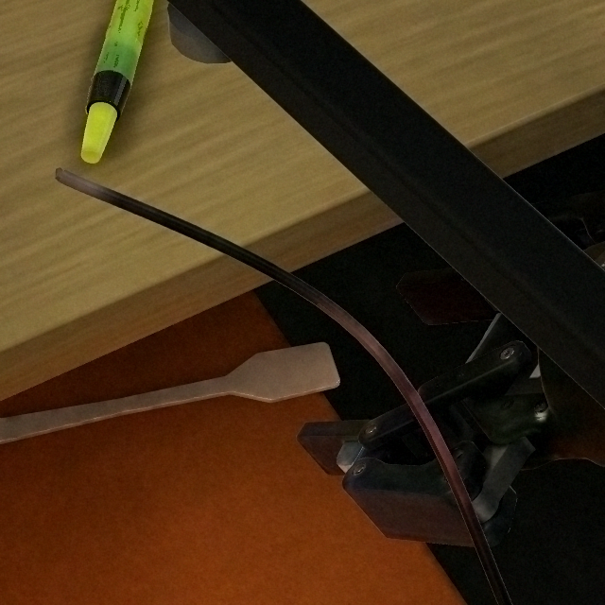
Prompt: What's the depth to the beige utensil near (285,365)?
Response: About 86.1cm

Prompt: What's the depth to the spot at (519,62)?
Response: About 75.8cm

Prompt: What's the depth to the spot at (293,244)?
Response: About 72.3cm

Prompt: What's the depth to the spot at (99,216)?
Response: About 71.3cm

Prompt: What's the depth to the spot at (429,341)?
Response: About 156.6cm

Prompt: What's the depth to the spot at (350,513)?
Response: About 82.2cm

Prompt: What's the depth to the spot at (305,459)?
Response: About 83.7cm

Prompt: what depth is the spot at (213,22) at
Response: About 60.9cm

